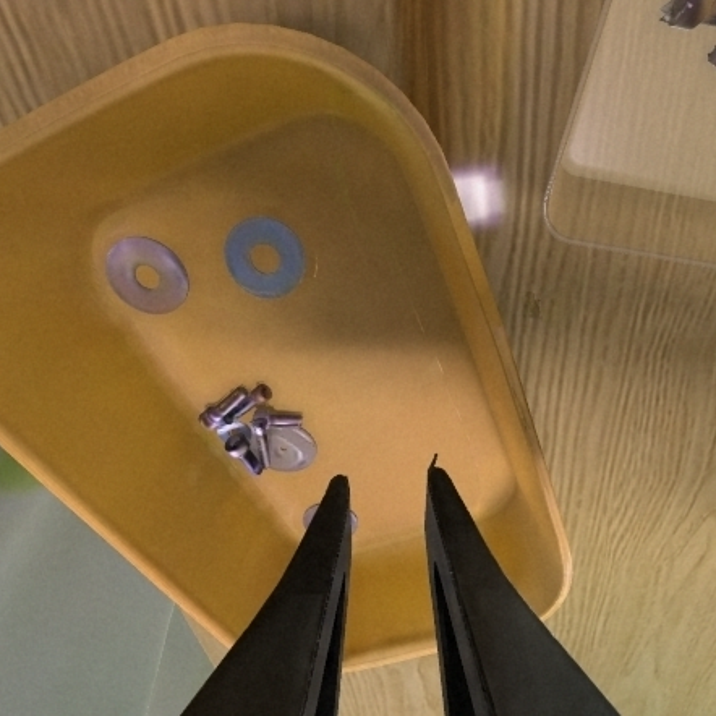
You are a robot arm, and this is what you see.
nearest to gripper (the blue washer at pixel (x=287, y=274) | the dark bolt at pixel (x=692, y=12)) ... The blue washer
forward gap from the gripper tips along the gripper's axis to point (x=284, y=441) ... 0.08 metres
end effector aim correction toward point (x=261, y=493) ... 0.07 metres left, then 0.11 metres down
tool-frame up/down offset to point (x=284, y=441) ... 0.07 metres down
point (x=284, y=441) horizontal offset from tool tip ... 0.05 metres left
